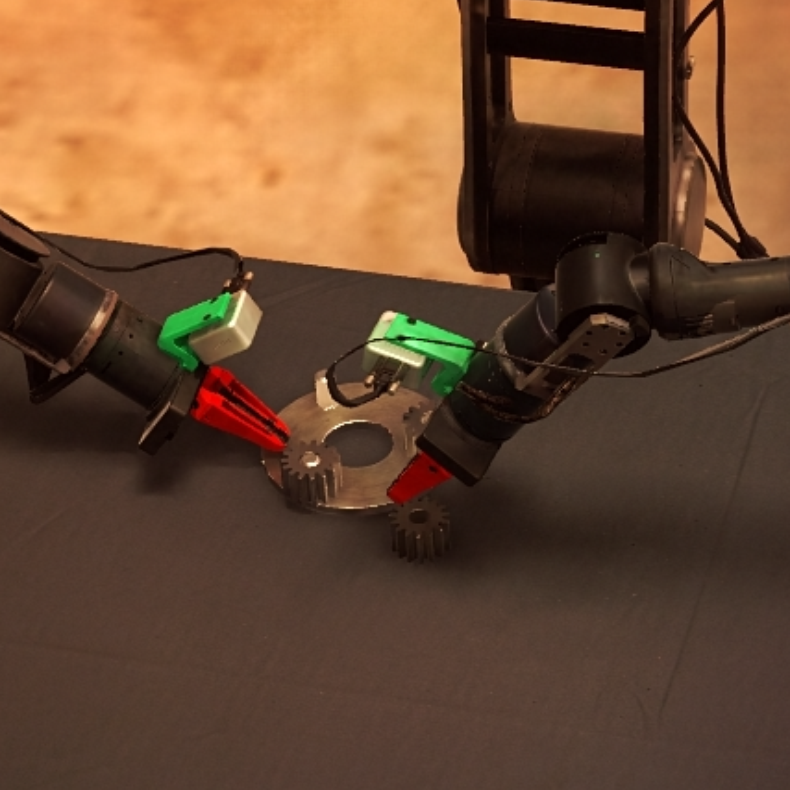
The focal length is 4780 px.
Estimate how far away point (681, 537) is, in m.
3.292
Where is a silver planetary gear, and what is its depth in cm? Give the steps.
Pixel: (328, 480)
Opposite edges: (310, 440), (310, 503)
Apparent size = 503 - 440 = 63 px
Real size ≈ 4.6 cm
Depth = focal length · real size / apparent size = 4780 · 4.6 / 63 = 349.0 cm
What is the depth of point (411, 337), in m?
3.120
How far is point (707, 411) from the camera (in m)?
3.393
